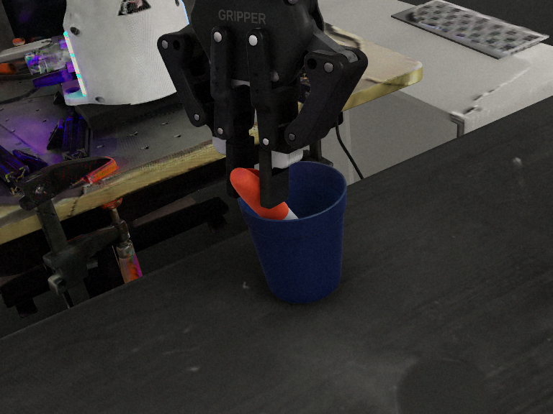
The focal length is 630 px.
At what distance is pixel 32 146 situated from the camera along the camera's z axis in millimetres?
756

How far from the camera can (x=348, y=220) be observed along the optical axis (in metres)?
0.533

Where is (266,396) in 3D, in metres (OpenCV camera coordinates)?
(-0.006, 0.118, 0.394)

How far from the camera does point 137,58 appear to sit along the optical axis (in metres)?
0.712

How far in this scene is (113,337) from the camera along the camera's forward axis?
455mm

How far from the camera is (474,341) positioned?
1.338ft

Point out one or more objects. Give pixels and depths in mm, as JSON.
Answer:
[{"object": "checkered pattern board", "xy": [455, 27], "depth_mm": 1232}]

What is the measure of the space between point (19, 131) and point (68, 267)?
0.727 feet

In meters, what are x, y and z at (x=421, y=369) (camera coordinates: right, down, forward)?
(0.090, 0.101, 0.396)

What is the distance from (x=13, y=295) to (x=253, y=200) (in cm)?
135.1

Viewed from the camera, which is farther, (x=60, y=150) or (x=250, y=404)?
(x=60, y=150)

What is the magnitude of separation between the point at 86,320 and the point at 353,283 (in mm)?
200

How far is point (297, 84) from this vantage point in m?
0.369

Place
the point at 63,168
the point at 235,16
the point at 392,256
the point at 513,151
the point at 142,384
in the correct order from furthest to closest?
the point at 63,168
the point at 513,151
the point at 392,256
the point at 142,384
the point at 235,16

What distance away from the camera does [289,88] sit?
36.4 centimetres

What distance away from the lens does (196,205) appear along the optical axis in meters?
1.791

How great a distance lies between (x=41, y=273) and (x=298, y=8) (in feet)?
4.769

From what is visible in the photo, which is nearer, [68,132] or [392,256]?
[392,256]
